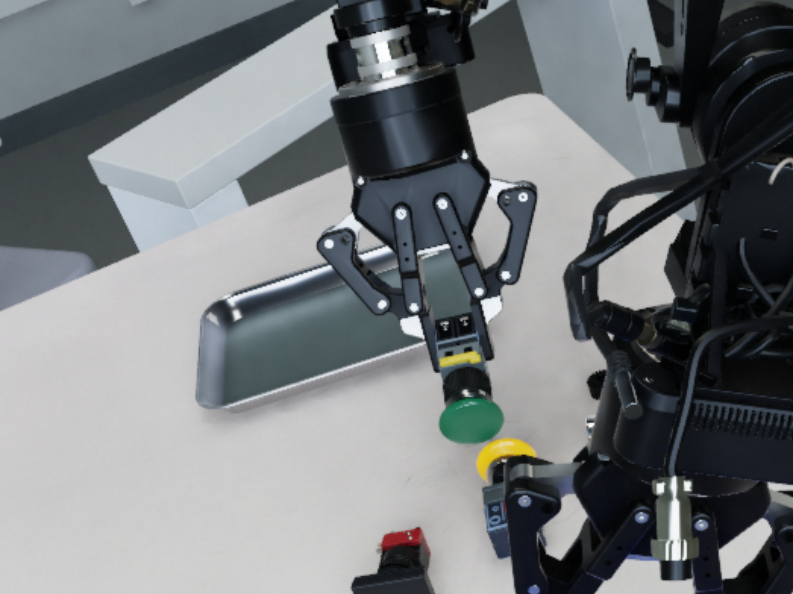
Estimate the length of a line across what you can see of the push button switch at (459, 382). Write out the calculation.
Real span ≈ 8.3 cm
Edge pixels: (439, 319), (478, 443)
Span in the image = sqrt((478 - 439)^2 + (443 - 319)^2) = 130 px
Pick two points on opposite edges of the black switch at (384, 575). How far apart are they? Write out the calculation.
Real span ≈ 4.7 cm
Edge pixels: (353, 580), (427, 569)
Span in the image = sqrt((427 - 353)^2 + (580 - 569)^2) = 75 px
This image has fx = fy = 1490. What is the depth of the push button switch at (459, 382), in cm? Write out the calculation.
Depth = focal length * real span / span in the image = 1490 * 8.3 / 130 = 95.1 cm
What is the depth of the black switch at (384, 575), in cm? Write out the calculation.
Depth = focal length * real span / span in the image = 1490 * 4.7 / 75 = 93.4 cm
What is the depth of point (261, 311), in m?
1.265
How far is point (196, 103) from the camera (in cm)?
183.1
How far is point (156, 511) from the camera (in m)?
1.075
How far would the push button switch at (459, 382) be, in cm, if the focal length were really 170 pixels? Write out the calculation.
Depth = focal length * real span / span in the image = 170 * 8.3 / 130 = 10.9 cm
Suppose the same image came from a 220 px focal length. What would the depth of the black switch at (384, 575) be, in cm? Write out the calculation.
Depth = focal length * real span / span in the image = 220 * 4.7 / 75 = 13.8 cm
